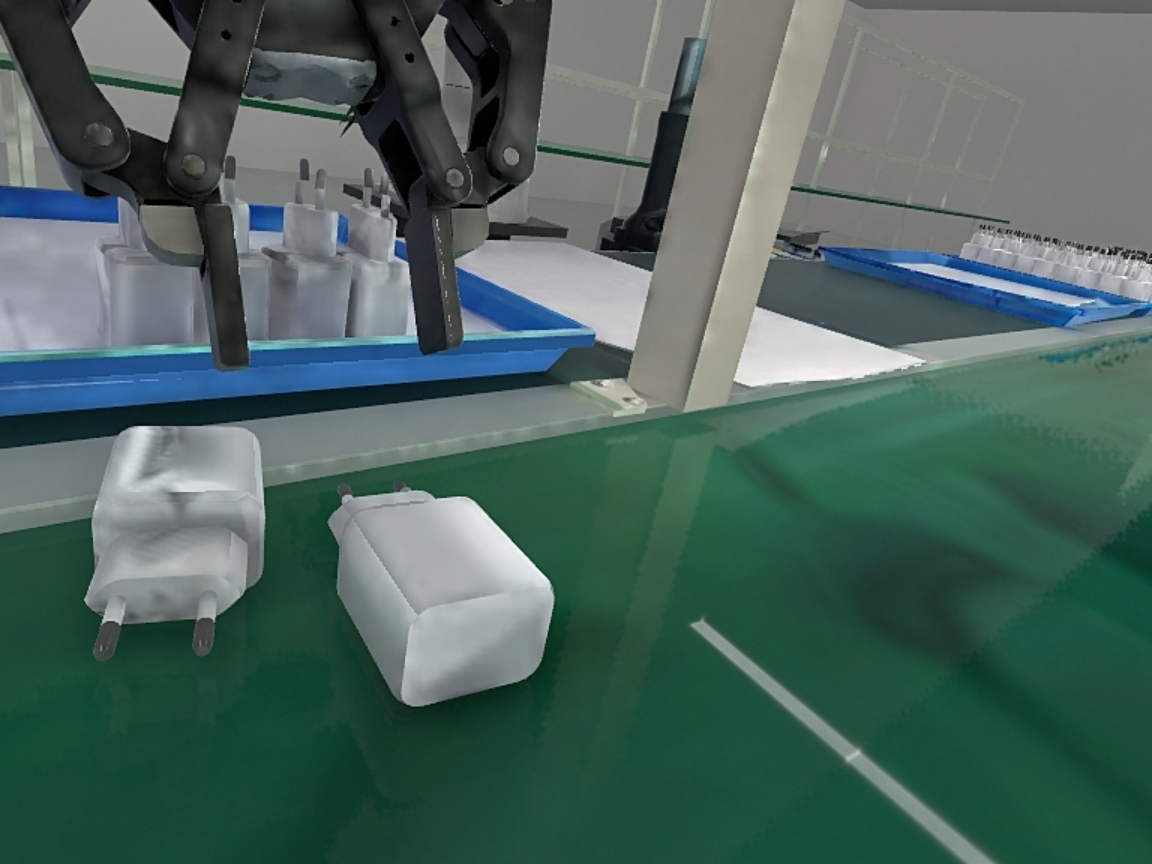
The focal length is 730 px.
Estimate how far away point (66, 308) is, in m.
0.342
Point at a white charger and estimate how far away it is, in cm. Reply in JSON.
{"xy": [465, 617], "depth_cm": 16.2}
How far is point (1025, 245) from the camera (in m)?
1.362
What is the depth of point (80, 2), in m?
0.170
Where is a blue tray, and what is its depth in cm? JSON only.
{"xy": [510, 347], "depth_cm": 35.2}
